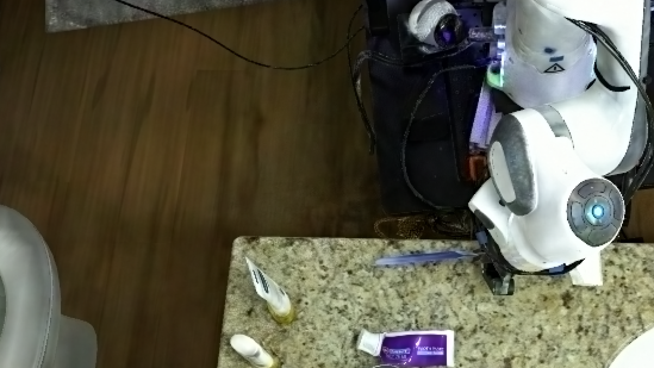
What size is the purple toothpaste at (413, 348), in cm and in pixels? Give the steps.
True size: about 10.7 cm
Endpoints: (376, 348), (453, 348)
Size in pixels = 453 - 376 = 77 px
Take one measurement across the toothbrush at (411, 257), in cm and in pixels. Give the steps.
True size: about 14.4 cm
Endpoints: (374, 261), (473, 253)
Size in pixels = sqrt((473 - 374)^2 + (261 - 253)^2) = 99 px
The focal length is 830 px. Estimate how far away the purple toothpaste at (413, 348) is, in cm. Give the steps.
Distance = focal length * true size / size in pixels = 830 * 10.7 / 77 = 115.3 cm
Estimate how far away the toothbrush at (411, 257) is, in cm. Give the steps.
Distance = focal length * true size / size in pixels = 830 * 14.4 / 99 = 120.7 cm
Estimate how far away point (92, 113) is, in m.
2.290
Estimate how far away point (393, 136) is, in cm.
141.8
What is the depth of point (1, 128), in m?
2.285
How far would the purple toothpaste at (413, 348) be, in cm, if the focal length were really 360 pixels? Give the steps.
Distance = focal length * true size / size in pixels = 360 * 10.7 / 77 = 50.0 cm
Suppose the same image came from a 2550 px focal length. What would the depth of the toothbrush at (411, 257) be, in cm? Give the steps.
Distance = focal length * true size / size in pixels = 2550 * 14.4 / 99 = 370.9 cm
